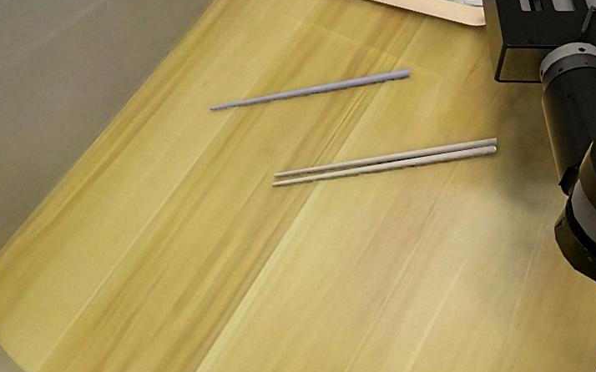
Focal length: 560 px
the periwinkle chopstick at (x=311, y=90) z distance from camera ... 0.689 m
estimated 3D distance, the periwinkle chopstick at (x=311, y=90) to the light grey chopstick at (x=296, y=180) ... 0.125 m
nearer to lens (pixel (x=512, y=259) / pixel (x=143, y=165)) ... pixel (x=512, y=259)
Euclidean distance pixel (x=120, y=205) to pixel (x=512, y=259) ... 0.434 m
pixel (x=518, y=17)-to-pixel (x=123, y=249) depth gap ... 0.173 m
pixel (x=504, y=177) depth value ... 0.609 m
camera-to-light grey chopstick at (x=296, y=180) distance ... 0.635 m
